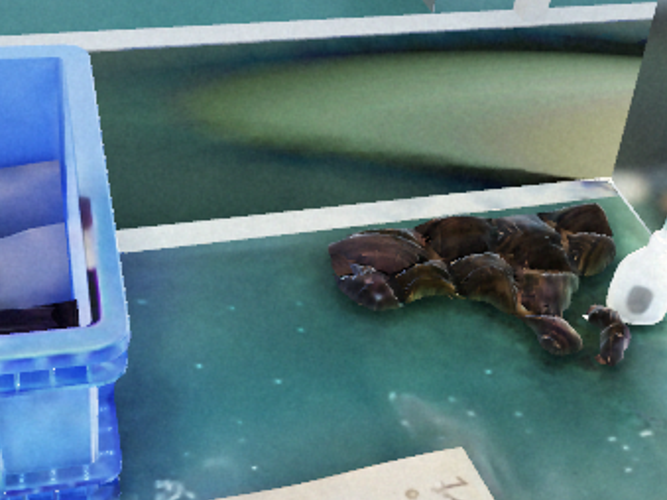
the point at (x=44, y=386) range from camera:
524 mm
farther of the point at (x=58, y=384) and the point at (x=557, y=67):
The point at (x=557, y=67)
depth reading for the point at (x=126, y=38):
1059 mm
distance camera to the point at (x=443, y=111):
1017 mm
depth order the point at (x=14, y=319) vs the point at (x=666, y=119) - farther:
The point at (x=666, y=119)
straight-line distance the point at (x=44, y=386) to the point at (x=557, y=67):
758 mm
